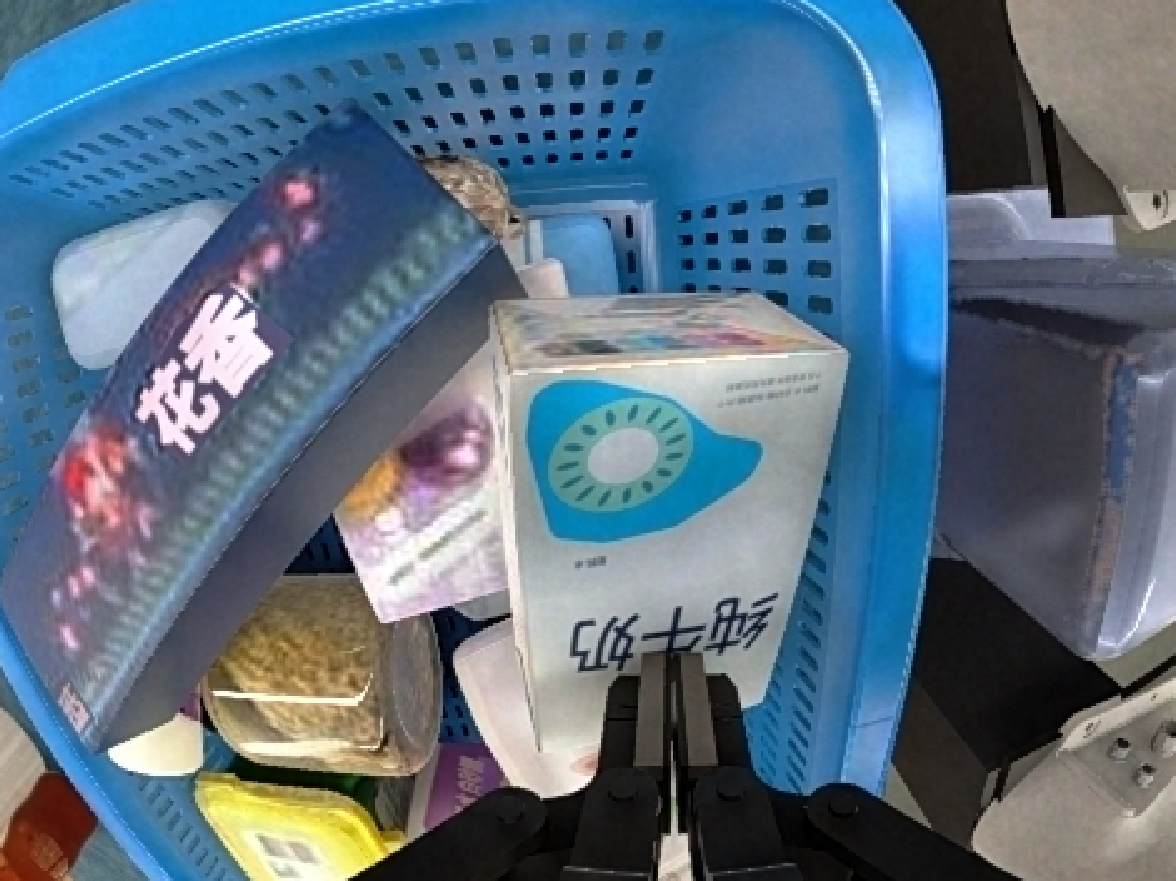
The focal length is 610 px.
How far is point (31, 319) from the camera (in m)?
0.11
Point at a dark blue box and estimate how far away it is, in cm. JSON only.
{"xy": [369, 266], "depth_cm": 10.6}
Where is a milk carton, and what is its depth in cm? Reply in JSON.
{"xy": [674, 494], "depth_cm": 11.1}
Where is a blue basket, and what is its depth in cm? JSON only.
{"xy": [794, 23], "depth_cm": 9.4}
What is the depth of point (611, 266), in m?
0.18
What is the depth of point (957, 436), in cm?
39.4
